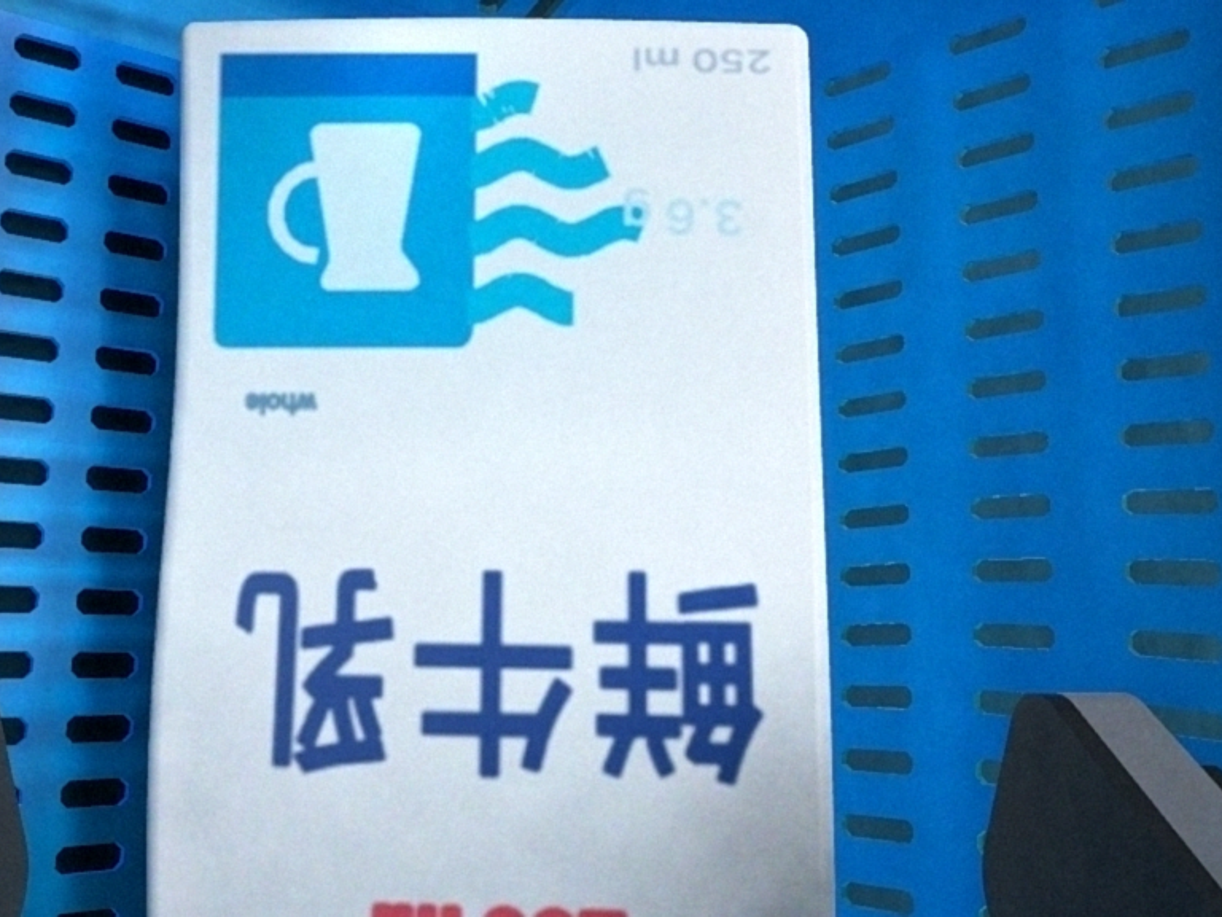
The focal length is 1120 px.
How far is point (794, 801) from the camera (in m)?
0.103
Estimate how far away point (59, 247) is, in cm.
13.6
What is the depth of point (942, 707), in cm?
12.8
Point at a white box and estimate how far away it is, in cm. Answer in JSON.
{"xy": [517, 564], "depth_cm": 10.9}
